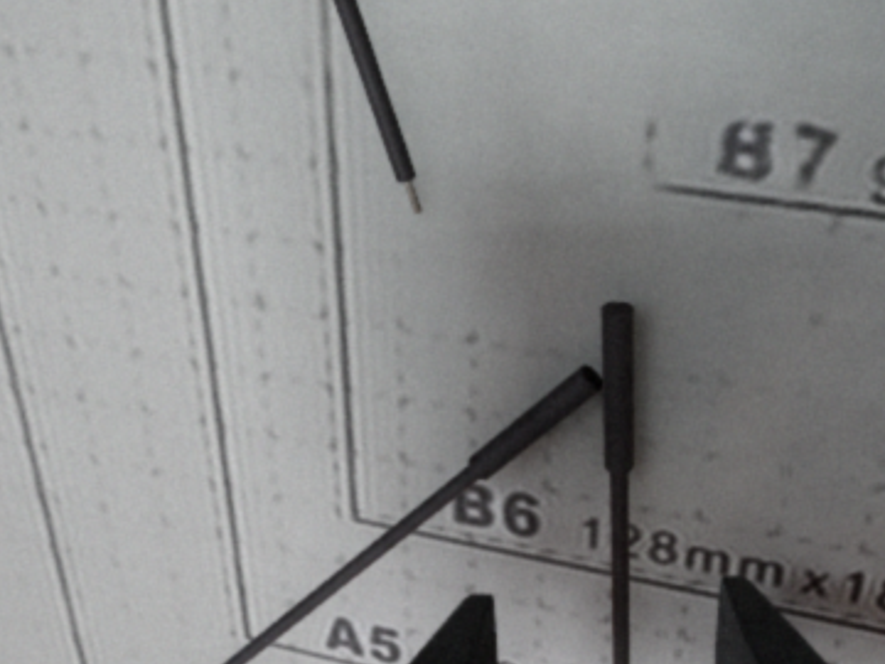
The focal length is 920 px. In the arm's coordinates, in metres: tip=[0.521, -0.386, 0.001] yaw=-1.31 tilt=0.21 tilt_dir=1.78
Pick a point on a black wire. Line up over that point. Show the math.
Black wire: at (369, 77)
Spot straight below the gripper: (625, 559)
Error right in the picture ≈ -0.029 m
Error up in the picture ≈ 0.062 m
Picture right, in the arm's axes = (cos(yaw), sin(yaw)) = (cos(-1.31), sin(-1.31)) = (0.258, -0.966)
Picture up, in the arm's axes = (-sin(yaw), cos(yaw)) = (0.966, 0.258)
Move = error right × picture right + error up × picture up = -0.029 × (0.258, -0.966) + 0.062 × (0.966, 0.258) = (0.052, 0.044) m
Target = tip + move = (0.521, -0.386) + (0.052, 0.044) = (0.573, -0.342) m
Distance to move = √(0.052² + 0.044²) = 0.068 m
Already lined up (within 0.02 m)? 0.068 ≥ 0.02, so no
